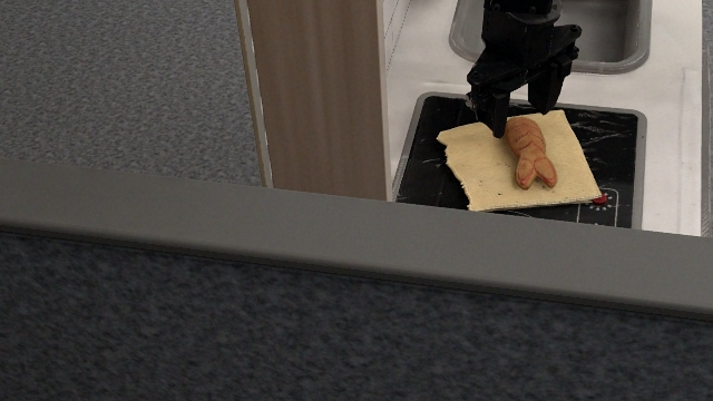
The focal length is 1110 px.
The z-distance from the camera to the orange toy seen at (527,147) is eighty-eight centimetres.
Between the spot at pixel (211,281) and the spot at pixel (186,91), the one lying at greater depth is the spot at pixel (186,91).
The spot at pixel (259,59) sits sixty-two centimetres from the camera.
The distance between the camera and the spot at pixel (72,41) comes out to two hundred twenty-two centimetres.
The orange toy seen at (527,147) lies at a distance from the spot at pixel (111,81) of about one hundred thirty-eight centimetres.
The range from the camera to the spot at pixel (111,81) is two hundred eleven centimetres.
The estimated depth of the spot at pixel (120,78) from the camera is two hundred twelve centimetres.
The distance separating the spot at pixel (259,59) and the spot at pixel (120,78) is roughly one hundred fifty-six centimetres.
